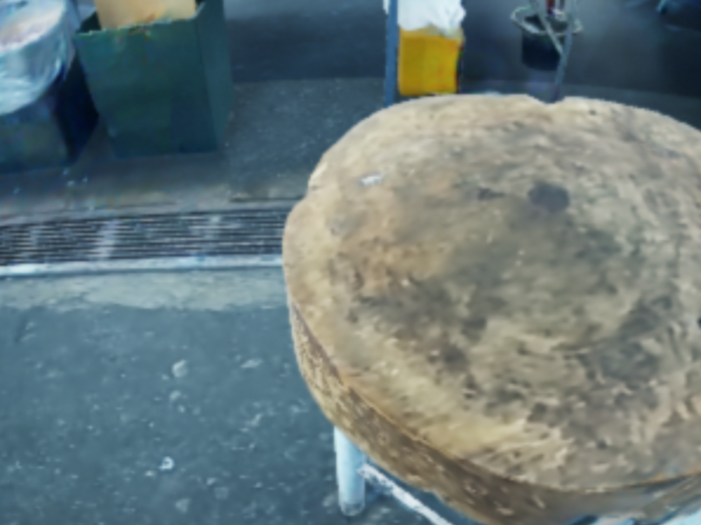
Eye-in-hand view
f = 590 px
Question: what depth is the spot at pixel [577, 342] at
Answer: 42 cm from the camera.

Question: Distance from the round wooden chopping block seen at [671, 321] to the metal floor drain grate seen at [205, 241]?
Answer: approx 150 cm

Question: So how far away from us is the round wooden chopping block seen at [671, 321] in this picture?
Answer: Depth: 43 cm.

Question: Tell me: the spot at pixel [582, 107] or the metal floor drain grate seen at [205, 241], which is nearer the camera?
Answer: It's the spot at pixel [582, 107].

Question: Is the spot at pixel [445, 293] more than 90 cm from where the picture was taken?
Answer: no

